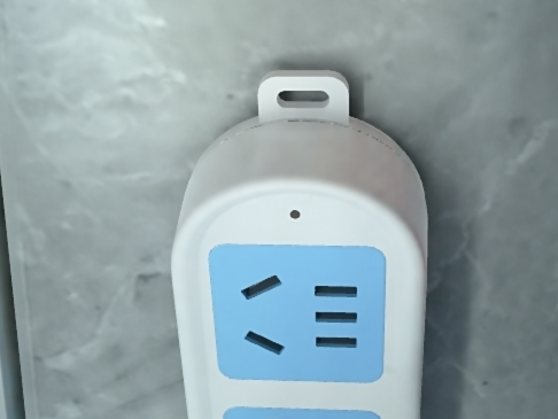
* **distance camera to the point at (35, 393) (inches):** 10.0
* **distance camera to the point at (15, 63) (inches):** 8.0
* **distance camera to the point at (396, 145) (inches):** 7.8
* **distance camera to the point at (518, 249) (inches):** 8.5
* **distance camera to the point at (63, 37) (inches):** 7.8
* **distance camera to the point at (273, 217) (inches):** 7.1
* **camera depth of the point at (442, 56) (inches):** 7.6
